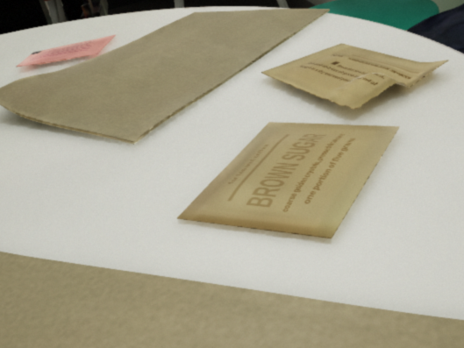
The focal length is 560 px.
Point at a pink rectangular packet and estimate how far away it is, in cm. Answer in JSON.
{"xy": [89, 50], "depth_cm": 36.0}
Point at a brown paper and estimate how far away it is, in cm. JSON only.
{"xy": [132, 78], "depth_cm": 28.8}
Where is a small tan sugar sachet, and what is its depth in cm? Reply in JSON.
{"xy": [297, 195], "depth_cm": 16.4}
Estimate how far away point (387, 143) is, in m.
0.18
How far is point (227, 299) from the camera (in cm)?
13.4
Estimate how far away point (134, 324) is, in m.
0.13
